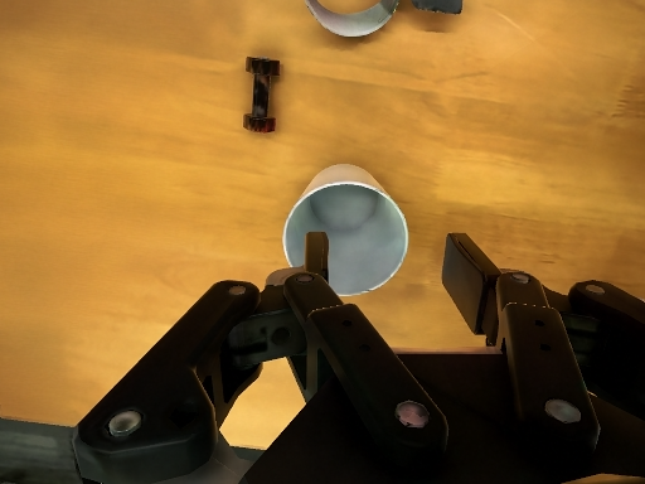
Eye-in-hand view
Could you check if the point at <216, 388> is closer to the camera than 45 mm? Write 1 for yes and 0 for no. 0
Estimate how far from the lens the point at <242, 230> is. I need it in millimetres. ~360 mm
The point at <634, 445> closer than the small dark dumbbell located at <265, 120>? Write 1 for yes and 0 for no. 1
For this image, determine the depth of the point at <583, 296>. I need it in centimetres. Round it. ~12 cm
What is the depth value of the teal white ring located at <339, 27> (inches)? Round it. ~11 in
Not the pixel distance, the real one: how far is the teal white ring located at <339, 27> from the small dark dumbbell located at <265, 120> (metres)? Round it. ~0.08 m
